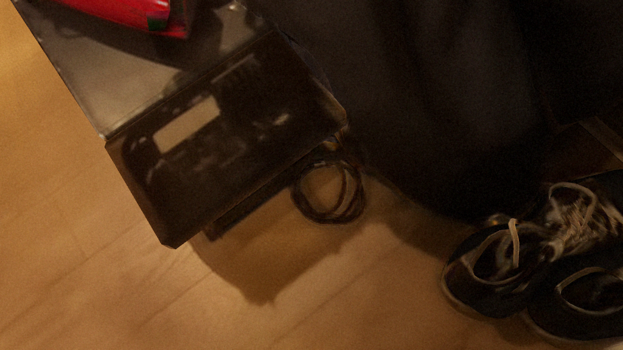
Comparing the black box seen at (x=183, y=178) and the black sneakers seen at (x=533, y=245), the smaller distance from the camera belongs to the black box.
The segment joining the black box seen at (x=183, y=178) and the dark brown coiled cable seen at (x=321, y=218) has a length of 0.252 m.
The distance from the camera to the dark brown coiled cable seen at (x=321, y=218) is 0.533 m.
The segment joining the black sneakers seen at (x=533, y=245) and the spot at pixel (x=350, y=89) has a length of 0.235 m.
